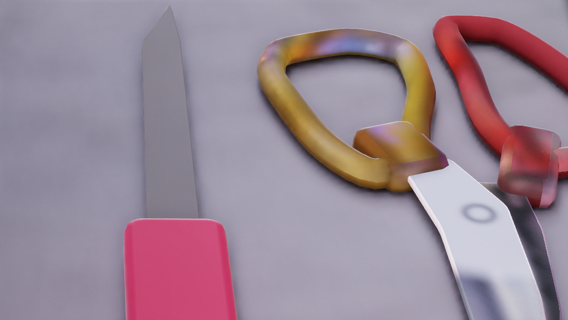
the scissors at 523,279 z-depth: 44 cm
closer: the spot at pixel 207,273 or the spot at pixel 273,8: the spot at pixel 207,273
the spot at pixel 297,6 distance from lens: 58 cm
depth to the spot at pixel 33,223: 46 cm
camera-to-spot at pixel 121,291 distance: 44 cm
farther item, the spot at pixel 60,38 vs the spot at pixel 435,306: the spot at pixel 60,38
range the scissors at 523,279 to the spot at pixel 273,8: 17 cm
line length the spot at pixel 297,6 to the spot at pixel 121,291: 18 cm
